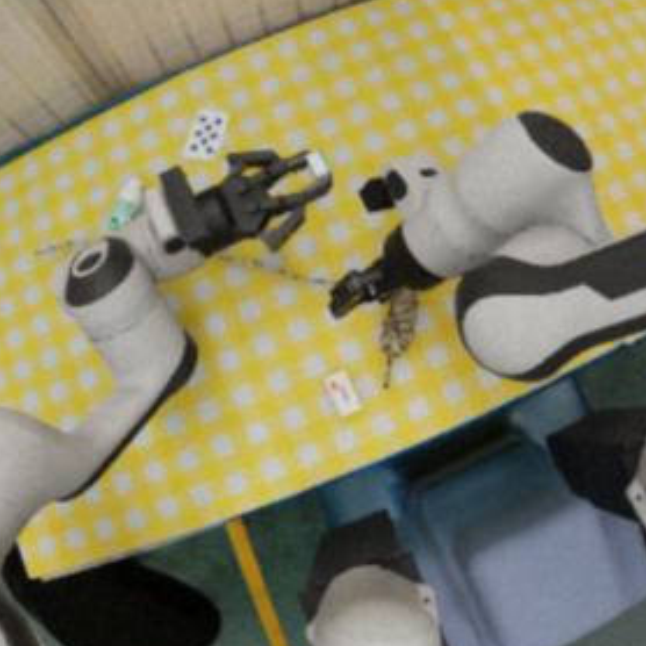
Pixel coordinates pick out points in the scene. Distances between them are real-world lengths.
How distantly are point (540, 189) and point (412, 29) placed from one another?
0.61 m

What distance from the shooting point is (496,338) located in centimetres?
40.2

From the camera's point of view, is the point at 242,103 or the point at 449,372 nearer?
the point at 449,372

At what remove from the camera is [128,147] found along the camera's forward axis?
88.8cm

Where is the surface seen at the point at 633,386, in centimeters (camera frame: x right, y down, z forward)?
(88.3, 18.5, 149.1)

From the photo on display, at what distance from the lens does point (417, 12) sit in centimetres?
89.6

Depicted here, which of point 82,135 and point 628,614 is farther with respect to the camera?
point 628,614

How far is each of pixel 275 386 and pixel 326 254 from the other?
20.4 centimetres

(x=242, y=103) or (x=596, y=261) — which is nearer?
(x=596, y=261)

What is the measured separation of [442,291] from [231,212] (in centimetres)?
33.1

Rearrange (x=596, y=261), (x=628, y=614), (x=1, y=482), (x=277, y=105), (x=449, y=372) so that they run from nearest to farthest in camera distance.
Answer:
(x=596, y=261) < (x=1, y=482) < (x=449, y=372) < (x=277, y=105) < (x=628, y=614)

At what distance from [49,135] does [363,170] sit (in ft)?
1.80

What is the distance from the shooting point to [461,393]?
79.1 centimetres

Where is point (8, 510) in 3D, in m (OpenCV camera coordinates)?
(-0.242, 0.149, 0.391)

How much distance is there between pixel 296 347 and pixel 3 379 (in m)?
0.48

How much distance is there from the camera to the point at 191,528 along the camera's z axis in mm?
780

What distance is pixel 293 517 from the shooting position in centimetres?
149.8

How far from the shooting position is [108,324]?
0.56 meters

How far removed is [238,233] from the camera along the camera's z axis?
0.66 metres

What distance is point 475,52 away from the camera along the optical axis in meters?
0.88

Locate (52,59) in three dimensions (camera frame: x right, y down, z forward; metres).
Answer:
(-0.462, -0.456, 0.855)

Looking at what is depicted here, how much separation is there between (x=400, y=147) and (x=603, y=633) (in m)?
1.45

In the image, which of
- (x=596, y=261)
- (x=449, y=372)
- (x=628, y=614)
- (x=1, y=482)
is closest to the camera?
(x=596, y=261)
